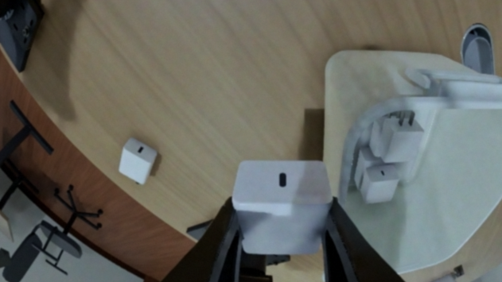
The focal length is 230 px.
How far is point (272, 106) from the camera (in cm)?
25.9
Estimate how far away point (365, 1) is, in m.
0.18
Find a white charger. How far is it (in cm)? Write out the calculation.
Location: (282, 189)
Edges: (233, 207), (330, 207)
Size in pixels = 330 - 233 = 97 px
True size: about 3.7 cm
Distance from the camera = focal length * true size / size in pixels = 230 * 3.7 / 97 = 8.8 cm
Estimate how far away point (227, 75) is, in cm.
23.7
